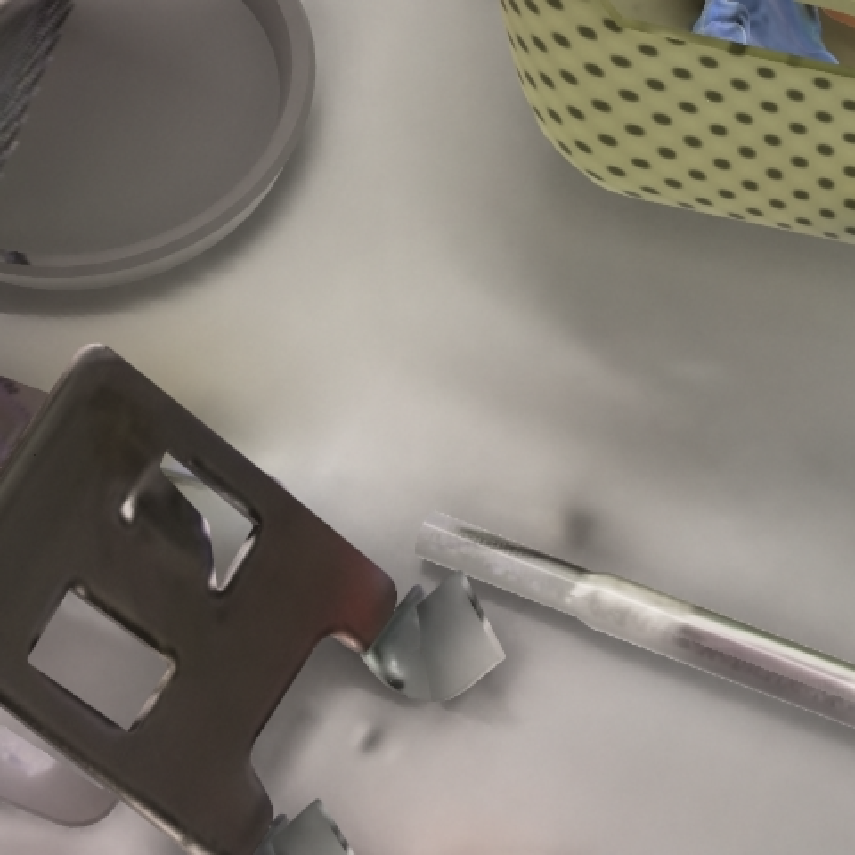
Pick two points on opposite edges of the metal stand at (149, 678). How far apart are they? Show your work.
True size: about 6.5 cm
Edges: (57, 824), (277, 479)
Size in pixels = sqrt((277 - 57)^2 + (824 - 479)^2) = 409 px
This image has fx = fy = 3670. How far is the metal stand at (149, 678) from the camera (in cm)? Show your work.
Distance = focal length * true size / size in pixels = 3670 * 6.5 / 409 = 58.3 cm
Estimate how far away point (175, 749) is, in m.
0.558
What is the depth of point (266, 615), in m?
0.572
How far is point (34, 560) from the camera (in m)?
0.541
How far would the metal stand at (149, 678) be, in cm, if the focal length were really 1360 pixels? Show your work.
Distance = focal length * true size / size in pixels = 1360 * 6.5 / 409 = 21.6 cm
